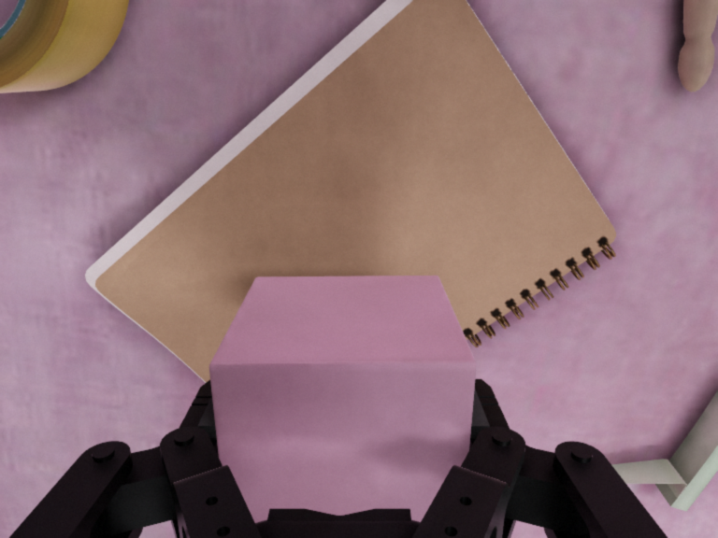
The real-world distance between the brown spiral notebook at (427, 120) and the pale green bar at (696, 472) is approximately 9 in.
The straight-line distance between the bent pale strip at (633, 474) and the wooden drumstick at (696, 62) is 8 in.
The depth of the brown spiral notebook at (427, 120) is 9 in.
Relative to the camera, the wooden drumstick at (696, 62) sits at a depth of 8 in.
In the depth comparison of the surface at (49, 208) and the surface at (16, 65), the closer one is the surface at (16, 65).
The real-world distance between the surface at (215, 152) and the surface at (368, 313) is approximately 5 in.
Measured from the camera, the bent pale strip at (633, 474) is 11 in away.
